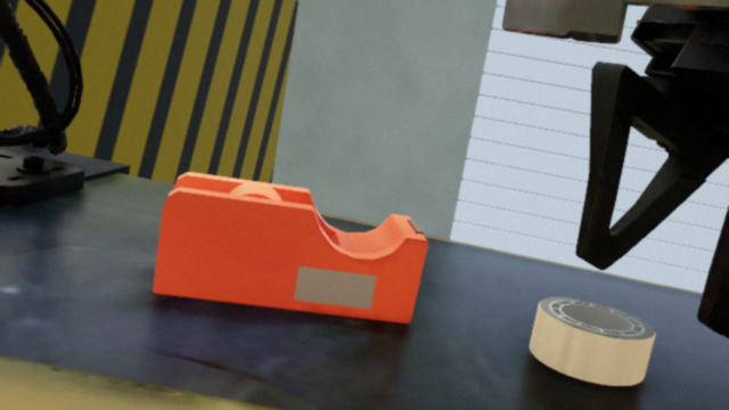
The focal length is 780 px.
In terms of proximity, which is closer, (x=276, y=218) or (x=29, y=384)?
(x=29, y=384)

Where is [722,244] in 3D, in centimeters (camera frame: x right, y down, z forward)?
(11.3, 1.2, 24.8)

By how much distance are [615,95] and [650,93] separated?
1.6 centimetres

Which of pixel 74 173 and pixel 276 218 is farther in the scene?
pixel 74 173

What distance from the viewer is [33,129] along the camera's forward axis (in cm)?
47.8

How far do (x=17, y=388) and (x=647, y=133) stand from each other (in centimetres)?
26.8

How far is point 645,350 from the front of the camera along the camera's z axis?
272 mm

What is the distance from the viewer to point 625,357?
0.879ft

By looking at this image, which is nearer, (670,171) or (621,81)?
(621,81)

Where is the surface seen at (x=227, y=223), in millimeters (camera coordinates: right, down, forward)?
(-49, 7, 279)

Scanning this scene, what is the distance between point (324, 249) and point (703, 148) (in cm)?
16.5

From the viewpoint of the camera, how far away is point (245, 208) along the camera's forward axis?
10.96 inches

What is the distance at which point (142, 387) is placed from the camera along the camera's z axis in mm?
152

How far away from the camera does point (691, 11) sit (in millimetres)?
289

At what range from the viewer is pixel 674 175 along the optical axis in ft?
1.07

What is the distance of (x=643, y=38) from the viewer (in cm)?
31.5

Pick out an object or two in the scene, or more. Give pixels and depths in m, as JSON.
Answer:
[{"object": "beige tape roll", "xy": [562, 339], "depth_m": 0.272}, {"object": "orange dispenser", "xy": [292, 276], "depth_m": 0.286}]

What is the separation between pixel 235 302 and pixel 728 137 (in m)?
0.21
